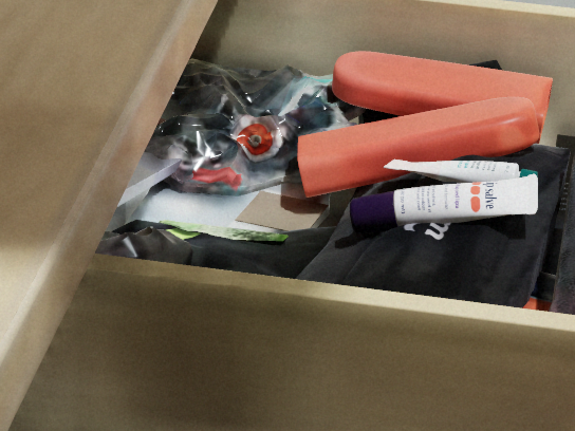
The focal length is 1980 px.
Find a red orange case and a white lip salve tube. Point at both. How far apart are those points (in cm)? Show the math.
Red orange case: at (490, 133), depth ≈ 93.1 cm
White lip salve tube: at (483, 195), depth ≈ 86.0 cm
Difference across the image ≈ 3.0 cm
Depth difference = 93.1 - 86.0 = 7.1 cm
Straight-line distance = √(difference across the image² + depth difference²) = √(3.0² + 7.1²) = 7.7 cm
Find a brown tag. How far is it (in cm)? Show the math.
Position in the image: (285, 212)
Edge pixels: (247, 205), (317, 220)
Apparent size = √((317 - 247)² + (220 - 205)²) = 72 px
True size ≈ 3.5 cm
Distance from the camera = focal length × true size / apparent size = 1980 × 3.5 / 72 = 96.2 cm
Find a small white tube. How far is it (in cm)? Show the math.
Position in the image: (477, 171)
Edge pixels: (410, 171), (519, 172)
Apparent size = √((519 - 410)² + (172 - 171)²) = 109 px
True size ≈ 5.0 cm
Distance from the camera = focal length × true size / apparent size = 1980 × 5.0 / 109 = 90.8 cm
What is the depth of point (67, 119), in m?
0.589
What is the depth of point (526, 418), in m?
0.762
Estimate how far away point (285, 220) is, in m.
0.940
